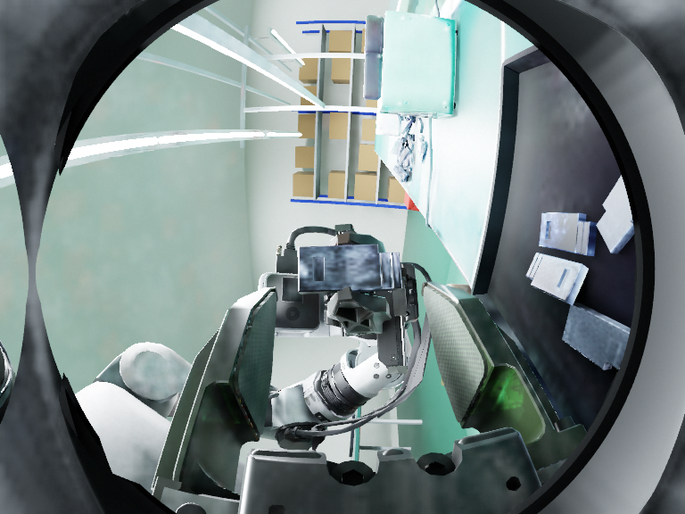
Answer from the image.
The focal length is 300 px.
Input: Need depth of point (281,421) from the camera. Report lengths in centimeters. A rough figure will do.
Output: Looks like 29 cm.
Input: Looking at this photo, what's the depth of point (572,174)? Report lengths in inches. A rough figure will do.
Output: Depth: 5 in.
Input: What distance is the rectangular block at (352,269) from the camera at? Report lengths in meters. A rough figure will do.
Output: Looks like 0.12 m.
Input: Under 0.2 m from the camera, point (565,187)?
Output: Yes.
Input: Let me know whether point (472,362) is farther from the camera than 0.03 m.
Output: Yes.
